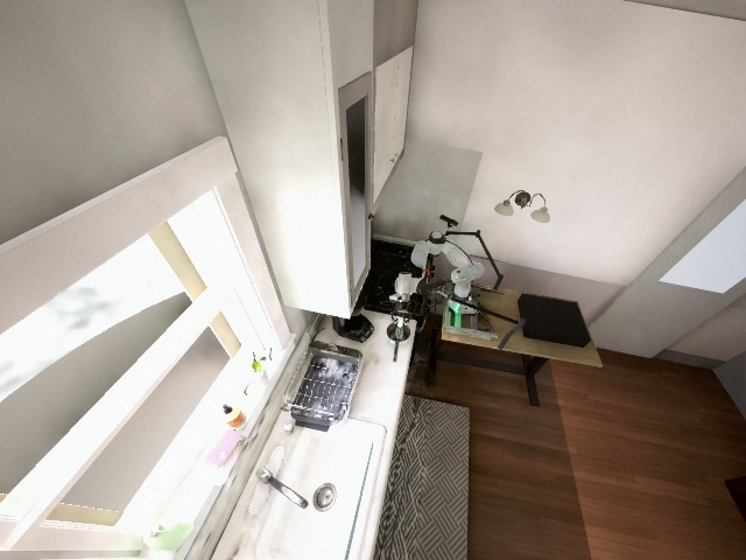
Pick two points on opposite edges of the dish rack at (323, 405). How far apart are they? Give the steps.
True size: about 37.7 cm
Opposite edges: (309, 428), (329, 358)
Size in pixels = sqrt((329 - 309)^2 + (428 - 358)^2) = 73 px
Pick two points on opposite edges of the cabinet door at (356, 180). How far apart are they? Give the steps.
True size: about 88.5 cm
Opposite edges: (354, 79), (359, 292)
Size in pixels = sqrt((359 - 354)^2 + (292 - 79)^2) = 213 px
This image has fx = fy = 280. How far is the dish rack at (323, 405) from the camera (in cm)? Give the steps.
Depth = focal length * true size / size in pixels = 280 * 37.7 / 73 = 144.6 cm
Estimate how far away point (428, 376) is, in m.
2.534
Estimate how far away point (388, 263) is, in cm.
237.5
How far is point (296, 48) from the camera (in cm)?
63.2
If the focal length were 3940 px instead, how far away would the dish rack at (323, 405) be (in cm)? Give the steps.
Depth = focal length * true size / size in pixels = 3940 * 37.7 / 73 = 2034.8 cm
